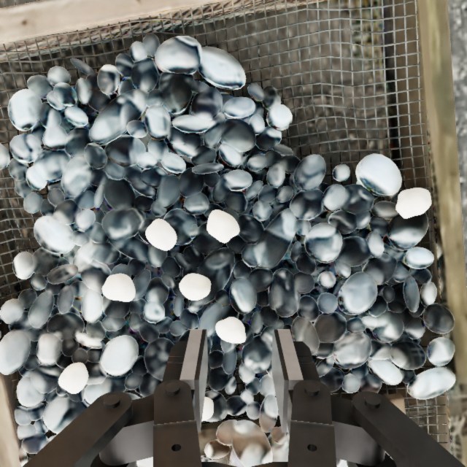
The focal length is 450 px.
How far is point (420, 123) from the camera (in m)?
0.337
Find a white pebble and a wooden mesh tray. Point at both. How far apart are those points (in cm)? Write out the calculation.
White pebble: at (195, 289), depth ~ 33.4 cm
Wooden mesh tray: at (28, 28), depth ~ 31.5 cm
Difference in the image plane ~ 21.6 cm
Depth difference = 33.4 - 31.5 = 1.9 cm
Distance = sqrt(difference in the image plane**2 + depth difference**2) = sqrt(21.6**2 + 1.9**2) = 21.7 cm
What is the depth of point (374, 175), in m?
0.334
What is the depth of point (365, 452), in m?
0.142
